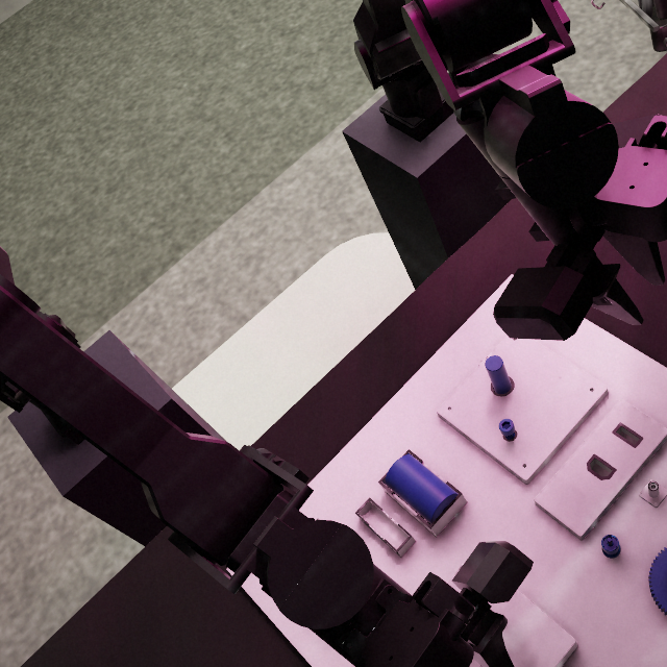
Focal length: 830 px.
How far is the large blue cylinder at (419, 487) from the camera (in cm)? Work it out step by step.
Physical span ≈ 5.9 cm
Edges: (393, 464), (444, 509)
Apparent span = √((444 - 393)² + (509 - 464)²) = 68 px
Depth = focal length × physical span / apparent span = 830 × 5.9 / 68 = 72.0 cm
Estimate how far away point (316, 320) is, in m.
1.511
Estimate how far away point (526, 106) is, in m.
0.428
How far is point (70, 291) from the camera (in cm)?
216.2
